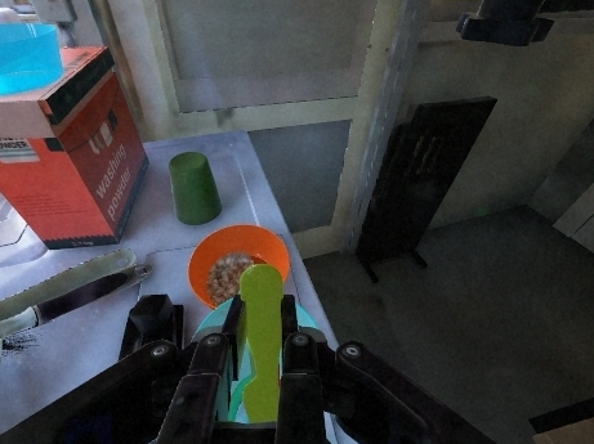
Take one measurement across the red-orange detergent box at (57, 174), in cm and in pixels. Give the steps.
Physical size ≈ 22.2 cm
Edges: (24, 91), (87, 247)
Size in pixels = √((87 - 24)² + (247 - 91)²) = 168 px
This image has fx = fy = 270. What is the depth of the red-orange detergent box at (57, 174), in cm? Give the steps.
Distance = focal length · physical size / size in pixels = 270 · 22.2 / 168 = 35.7 cm
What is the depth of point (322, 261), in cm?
146.2
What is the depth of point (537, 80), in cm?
114.7
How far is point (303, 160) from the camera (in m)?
1.06
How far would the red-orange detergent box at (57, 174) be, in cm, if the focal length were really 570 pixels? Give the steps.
Distance = focal length · physical size / size in pixels = 570 · 22.2 / 168 = 75.3 cm
